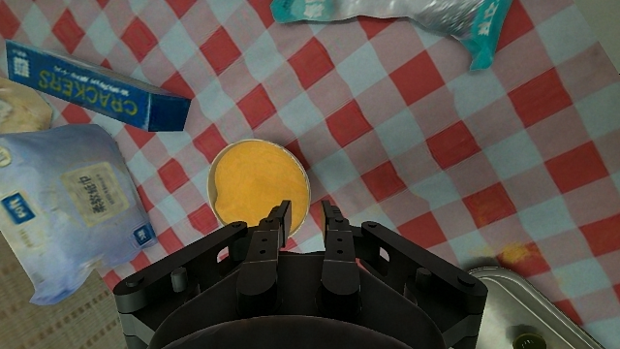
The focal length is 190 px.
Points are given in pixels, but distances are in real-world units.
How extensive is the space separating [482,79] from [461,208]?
141 mm

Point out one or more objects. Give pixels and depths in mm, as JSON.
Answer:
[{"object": "lavender tissue pack", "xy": [58, 182], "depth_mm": 257}, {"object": "blue long carton", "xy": [160, 115], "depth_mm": 237}]

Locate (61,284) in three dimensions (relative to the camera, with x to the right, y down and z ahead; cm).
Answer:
(-35.5, 15.7, 27.3)

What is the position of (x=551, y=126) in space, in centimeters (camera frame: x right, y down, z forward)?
(24.5, -4.9, 19.3)

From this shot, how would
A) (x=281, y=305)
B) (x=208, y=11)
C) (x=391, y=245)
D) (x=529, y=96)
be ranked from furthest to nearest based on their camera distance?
(x=208, y=11)
(x=529, y=96)
(x=391, y=245)
(x=281, y=305)

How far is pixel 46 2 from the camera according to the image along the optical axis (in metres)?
0.275

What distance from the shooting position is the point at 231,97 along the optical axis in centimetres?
25.1

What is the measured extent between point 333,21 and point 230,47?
129 mm

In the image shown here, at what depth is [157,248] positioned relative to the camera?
1.083ft

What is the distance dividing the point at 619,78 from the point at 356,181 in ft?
0.838

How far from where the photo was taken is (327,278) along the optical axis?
0.197 ft

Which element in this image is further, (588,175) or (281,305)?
(588,175)

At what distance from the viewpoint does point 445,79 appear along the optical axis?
202 mm

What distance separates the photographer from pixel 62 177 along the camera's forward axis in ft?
0.849

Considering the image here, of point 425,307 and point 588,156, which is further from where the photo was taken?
point 588,156

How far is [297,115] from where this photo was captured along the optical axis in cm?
23.9

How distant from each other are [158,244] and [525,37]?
0.551m

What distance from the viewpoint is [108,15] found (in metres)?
0.261
